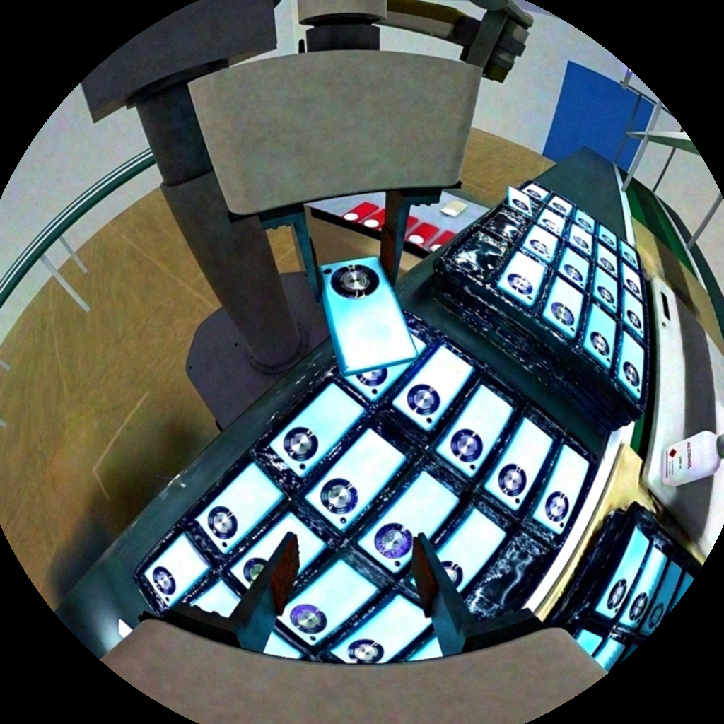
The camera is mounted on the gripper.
Determine if the end effector, advanced 20 mm along its pointing direction, would still be short of the cyan smartphone @ (372, 313).
(A) No
(B) Yes
(B)

How far forward of the tool tip is the spot at pixel (573, 484), along the tool axis?
(A) 68 mm
(B) 333 mm
(C) 116 mm
(D) 196 mm
(C)

The spot at pixel (573, 484) is to the right of the end effector, true?
(A) Yes
(B) No
(A)

up or down in the cam view to aim at the cyan smartphone @ (372, 313)
(A) down
(B) up
(B)

What distance separates the spot at pixel (551, 516) from the camera?
(A) 114 mm
(B) 56 mm
(C) 28 mm
(D) 231 mm
(D)

